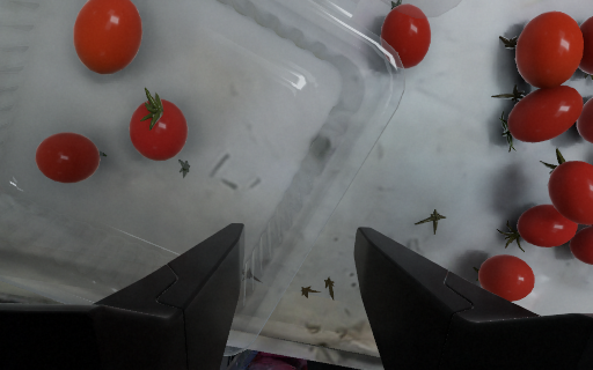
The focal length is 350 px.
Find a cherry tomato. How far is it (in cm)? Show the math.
Position in the image: (537, 229)
Edge pixels: (527, 209), (546, 247)
Span in the image = sqrt((546 - 527)^2 + (247 - 209)^2) = 42 px
Real span ≈ 2.3 cm
Depth = focal length * real span / span in the image = 350 * 2.3 / 42 = 19.2 cm
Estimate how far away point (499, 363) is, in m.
0.05
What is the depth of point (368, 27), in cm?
17.2
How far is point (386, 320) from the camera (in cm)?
8.3
